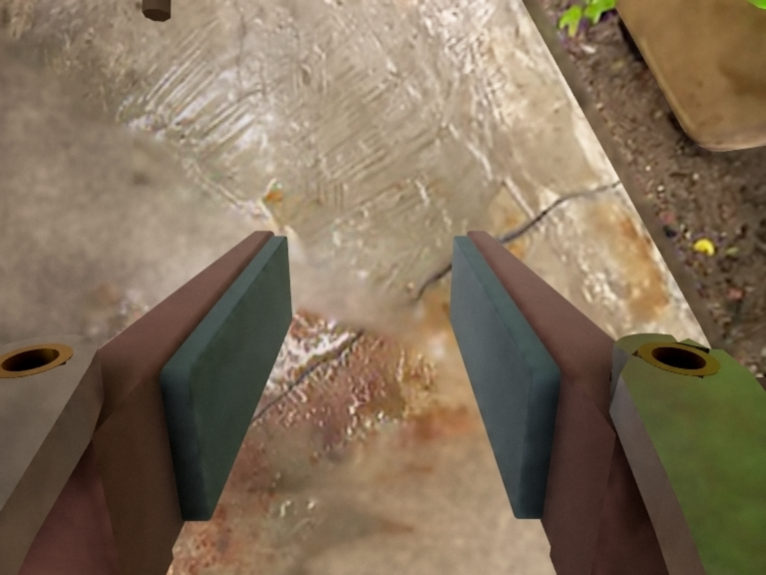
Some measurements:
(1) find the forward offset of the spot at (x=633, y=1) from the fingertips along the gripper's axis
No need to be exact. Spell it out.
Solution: Thirty-two centimetres.
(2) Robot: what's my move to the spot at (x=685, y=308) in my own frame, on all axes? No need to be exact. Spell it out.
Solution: Right by nineteen centimetres / down by eight centimetres / forward by eighteen centimetres.
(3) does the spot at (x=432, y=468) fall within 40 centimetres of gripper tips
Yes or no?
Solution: Yes.
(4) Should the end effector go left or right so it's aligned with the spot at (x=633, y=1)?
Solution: Right.
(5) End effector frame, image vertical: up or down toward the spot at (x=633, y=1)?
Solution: Up.
